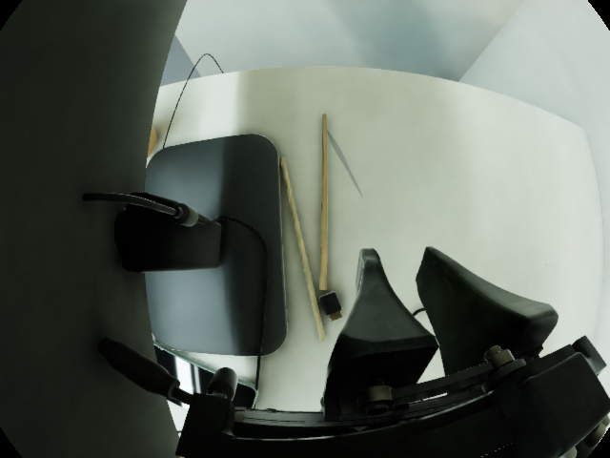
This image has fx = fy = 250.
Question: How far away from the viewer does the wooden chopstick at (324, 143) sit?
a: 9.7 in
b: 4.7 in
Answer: a: 9.7 in

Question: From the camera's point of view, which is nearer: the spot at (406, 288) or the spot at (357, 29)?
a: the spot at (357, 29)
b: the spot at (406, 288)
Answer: b: the spot at (406, 288)

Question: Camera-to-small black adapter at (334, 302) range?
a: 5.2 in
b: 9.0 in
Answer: b: 9.0 in

